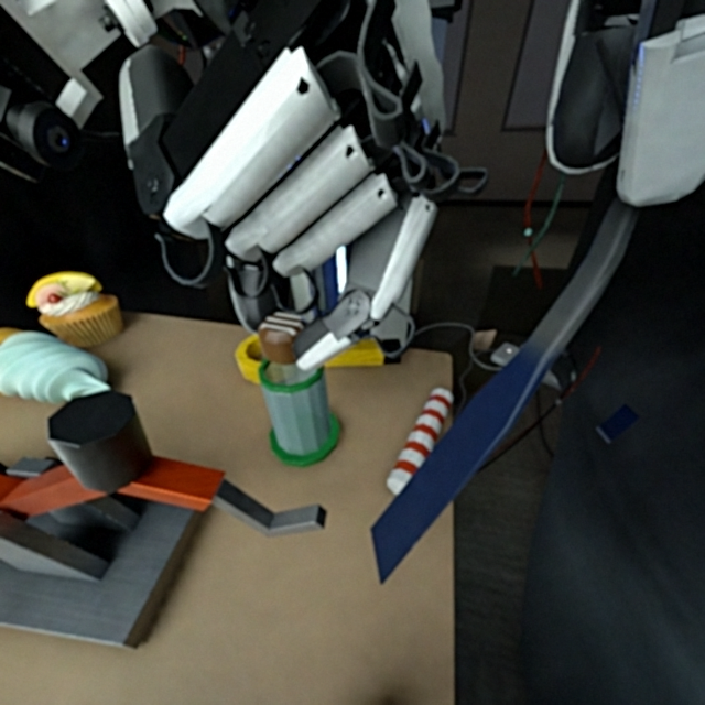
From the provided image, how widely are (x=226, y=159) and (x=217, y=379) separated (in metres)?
0.23

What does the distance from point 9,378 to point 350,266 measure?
0.951ft

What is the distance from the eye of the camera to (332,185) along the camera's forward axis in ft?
0.26

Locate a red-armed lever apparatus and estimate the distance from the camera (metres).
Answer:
[102, 587], 0.130 metres

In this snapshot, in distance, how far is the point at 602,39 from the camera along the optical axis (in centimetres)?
7.9

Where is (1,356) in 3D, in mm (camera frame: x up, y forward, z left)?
(-3, 221, 273)

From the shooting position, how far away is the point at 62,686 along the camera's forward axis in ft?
0.38

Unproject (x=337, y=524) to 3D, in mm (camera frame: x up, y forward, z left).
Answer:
(-98, 162, 8)

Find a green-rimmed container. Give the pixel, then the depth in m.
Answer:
[305,416], 0.170 m

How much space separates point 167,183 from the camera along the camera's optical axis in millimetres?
73

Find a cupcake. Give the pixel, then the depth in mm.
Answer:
[75, 324], 288 mm

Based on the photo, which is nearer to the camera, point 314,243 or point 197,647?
point 314,243

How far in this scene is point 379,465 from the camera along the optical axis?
19.0cm

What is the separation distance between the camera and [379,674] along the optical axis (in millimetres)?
116

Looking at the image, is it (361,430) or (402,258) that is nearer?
(402,258)

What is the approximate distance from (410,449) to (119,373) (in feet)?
0.92

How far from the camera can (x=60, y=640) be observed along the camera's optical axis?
0.13 metres

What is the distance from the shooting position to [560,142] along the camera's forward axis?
99 millimetres

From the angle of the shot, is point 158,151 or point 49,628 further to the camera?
point 49,628

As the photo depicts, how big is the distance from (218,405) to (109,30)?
21.3 centimetres
